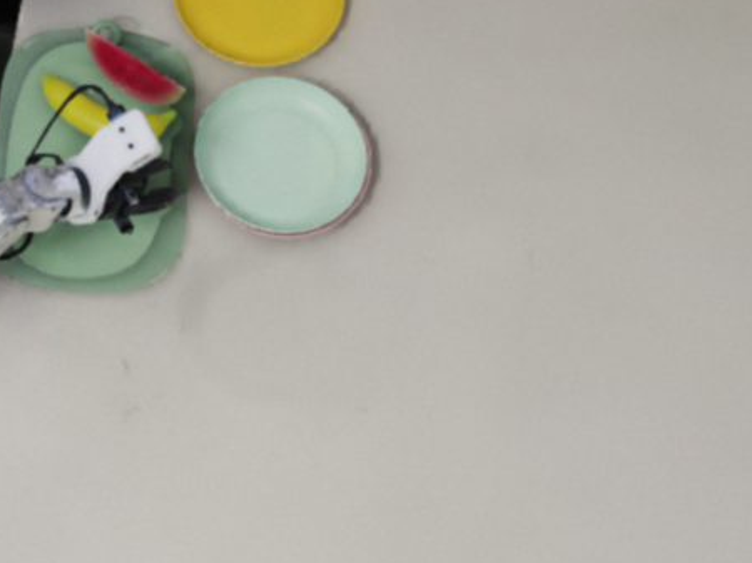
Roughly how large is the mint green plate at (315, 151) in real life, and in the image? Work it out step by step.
Physical size ≈ 19.3 cm
Edge pixels: (193, 155), (367, 155)
Apparent size = 367 - 193 = 174 px
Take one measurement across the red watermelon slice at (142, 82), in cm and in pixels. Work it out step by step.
Physical size ≈ 11.8 cm
Edge pixels: (86, 47), (175, 103)
Apparent size = sqrt((175 - 86)^2 + (103 - 47)^2) = 105 px
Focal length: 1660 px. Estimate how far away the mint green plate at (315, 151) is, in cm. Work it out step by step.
Depth = focal length * physical size / apparent size = 1660 * 19.3 / 174 = 184.1 cm
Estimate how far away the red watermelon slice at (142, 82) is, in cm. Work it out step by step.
Depth = focal length * physical size / apparent size = 1660 * 11.8 / 105 = 186.6 cm
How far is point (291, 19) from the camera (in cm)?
194.3
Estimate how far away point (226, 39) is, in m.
1.92
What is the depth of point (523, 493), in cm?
174.7
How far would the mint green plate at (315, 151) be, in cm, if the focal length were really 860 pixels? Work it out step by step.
Depth = focal length * physical size / apparent size = 860 * 19.3 / 174 = 95.4 cm
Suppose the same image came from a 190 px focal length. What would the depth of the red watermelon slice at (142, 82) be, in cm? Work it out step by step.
Depth = focal length * physical size / apparent size = 190 * 11.8 / 105 = 21.4 cm
